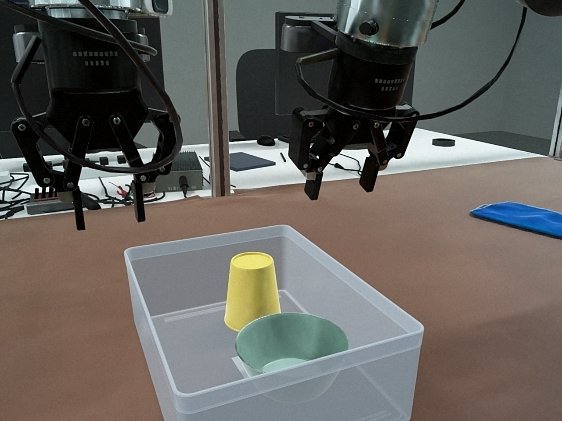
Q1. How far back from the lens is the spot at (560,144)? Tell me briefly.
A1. Approximately 1.63 meters.

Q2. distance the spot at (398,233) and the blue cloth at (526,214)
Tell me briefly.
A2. 0.31 meters or so.

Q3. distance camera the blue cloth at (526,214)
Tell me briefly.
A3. I'd say 1.06 meters.

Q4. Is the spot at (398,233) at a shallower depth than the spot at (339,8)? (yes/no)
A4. no

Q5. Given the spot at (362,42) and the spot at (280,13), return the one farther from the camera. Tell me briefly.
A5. I think the spot at (280,13).

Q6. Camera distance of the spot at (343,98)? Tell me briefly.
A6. It's roughly 0.46 meters from the lens.

